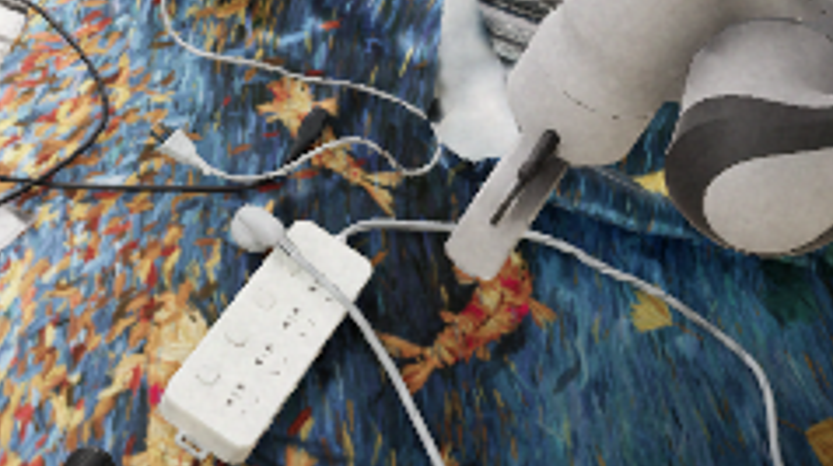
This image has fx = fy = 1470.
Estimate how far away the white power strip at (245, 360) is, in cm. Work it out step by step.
Actual span ≈ 7.3 cm
Edge pixels: (208, 333), (290, 394)
Span in the image = √((290 − 208)² + (394 − 333)²) = 102 px
Distance = focal length × actual span / span in the image = 1470 × 7.3 / 102 = 105.2 cm
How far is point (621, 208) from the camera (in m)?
1.27
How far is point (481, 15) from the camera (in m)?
1.35
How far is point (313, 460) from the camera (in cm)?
105.4
